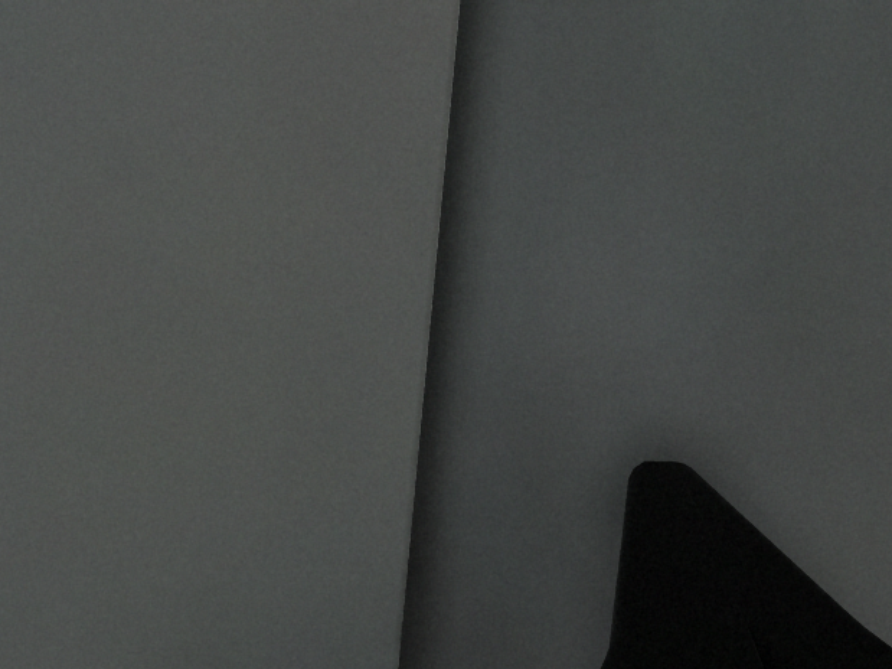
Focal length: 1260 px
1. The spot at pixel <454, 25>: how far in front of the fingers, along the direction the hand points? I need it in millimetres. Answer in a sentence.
It's 18 mm.
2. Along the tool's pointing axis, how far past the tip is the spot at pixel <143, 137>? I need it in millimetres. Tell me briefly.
7 mm in the pointing direction.
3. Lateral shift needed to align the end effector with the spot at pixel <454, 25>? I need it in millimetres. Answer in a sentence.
I'd say 17 mm left.
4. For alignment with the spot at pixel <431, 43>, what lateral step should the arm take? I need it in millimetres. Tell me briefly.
From here, 19 mm left.
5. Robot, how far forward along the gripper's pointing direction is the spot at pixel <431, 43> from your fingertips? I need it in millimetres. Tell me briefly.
About 17 mm along the axis.
